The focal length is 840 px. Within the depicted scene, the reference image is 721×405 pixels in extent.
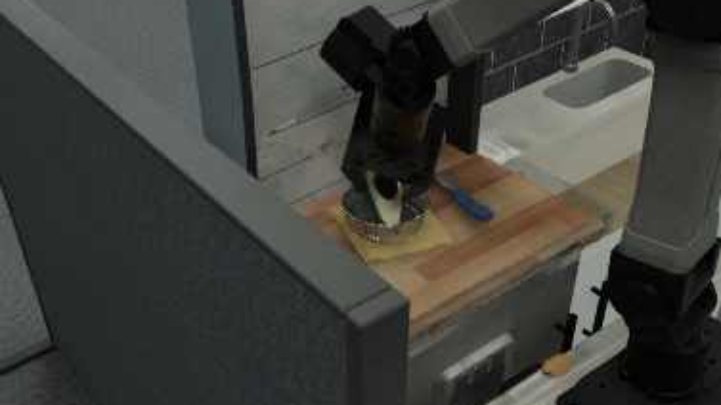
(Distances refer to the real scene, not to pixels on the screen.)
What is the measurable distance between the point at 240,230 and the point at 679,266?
347mm

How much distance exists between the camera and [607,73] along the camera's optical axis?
1.356 meters

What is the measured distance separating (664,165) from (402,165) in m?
0.301

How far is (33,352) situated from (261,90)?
1.005 meters

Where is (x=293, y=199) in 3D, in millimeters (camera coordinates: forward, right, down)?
(1027, -83, -3)

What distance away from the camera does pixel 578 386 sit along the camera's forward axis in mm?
792

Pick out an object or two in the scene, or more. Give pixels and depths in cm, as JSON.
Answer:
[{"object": "yellow cloth", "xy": [423, 237], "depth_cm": 98.2}]

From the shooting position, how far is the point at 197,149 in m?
0.714

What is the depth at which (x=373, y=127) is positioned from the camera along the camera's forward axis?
89.4cm

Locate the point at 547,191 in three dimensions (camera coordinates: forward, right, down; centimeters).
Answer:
(106.4, 22.3, -1.2)

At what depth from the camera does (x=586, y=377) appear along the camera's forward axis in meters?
0.809

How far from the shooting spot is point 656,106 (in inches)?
25.89

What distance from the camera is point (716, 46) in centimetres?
60.1

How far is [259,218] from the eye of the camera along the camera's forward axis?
2.074 feet

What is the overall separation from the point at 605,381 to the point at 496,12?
1.140 ft
